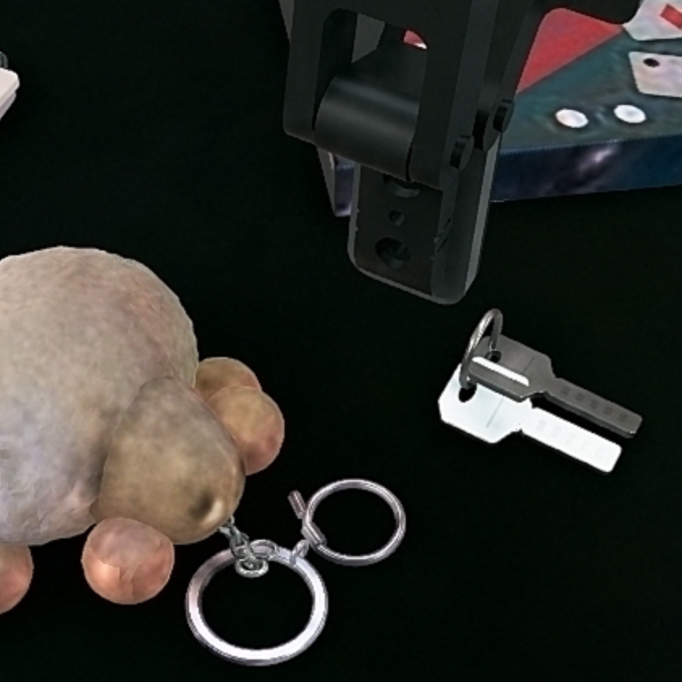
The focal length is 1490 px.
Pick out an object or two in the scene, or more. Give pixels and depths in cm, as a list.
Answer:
- silver keys (493,406): 33.8 cm
- plush keychain (99,348): 29.0 cm

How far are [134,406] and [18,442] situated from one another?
0.079 feet

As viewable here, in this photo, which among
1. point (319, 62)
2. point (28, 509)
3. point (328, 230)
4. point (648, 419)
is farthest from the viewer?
point (328, 230)

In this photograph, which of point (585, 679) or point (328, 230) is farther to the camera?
point (328, 230)

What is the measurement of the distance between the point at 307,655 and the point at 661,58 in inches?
7.83

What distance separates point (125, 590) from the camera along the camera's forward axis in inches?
11.40

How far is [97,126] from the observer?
0.405 meters

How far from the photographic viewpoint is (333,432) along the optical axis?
1.108ft

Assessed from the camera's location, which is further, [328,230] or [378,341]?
[328,230]

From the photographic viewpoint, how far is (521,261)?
37.7cm

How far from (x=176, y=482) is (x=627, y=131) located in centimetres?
16.4

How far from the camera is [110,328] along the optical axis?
0.294 metres

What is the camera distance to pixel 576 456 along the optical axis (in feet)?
1.089

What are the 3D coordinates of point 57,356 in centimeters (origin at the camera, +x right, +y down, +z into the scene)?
(-5.4, 0.3, 28.5)

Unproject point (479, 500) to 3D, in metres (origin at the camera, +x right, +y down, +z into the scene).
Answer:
(0.030, 0.035, 0.327)

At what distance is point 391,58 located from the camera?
0.216m

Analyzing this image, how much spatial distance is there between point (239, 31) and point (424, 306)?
119 mm

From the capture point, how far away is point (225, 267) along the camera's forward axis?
1.217ft
